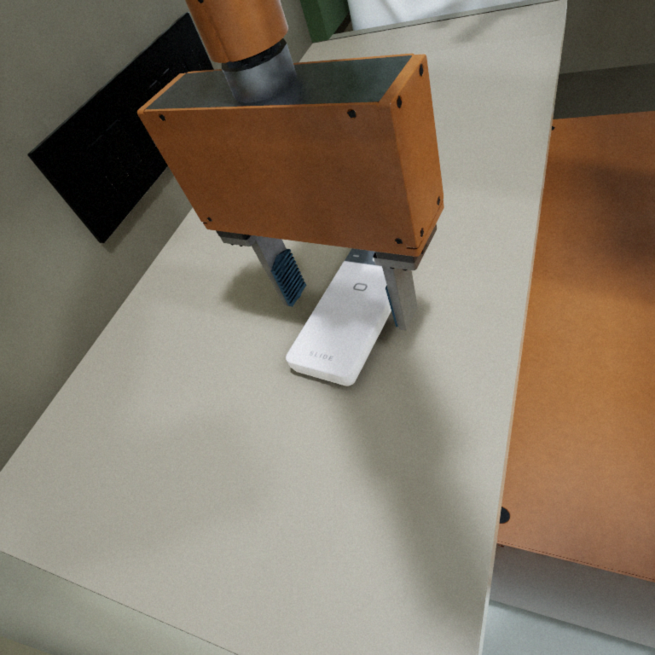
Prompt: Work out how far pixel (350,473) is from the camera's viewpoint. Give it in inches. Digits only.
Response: 12.4

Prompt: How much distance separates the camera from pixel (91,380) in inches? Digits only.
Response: 17.2

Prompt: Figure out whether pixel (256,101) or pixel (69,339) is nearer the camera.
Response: pixel (256,101)

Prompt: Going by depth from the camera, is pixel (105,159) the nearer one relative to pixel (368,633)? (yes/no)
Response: no

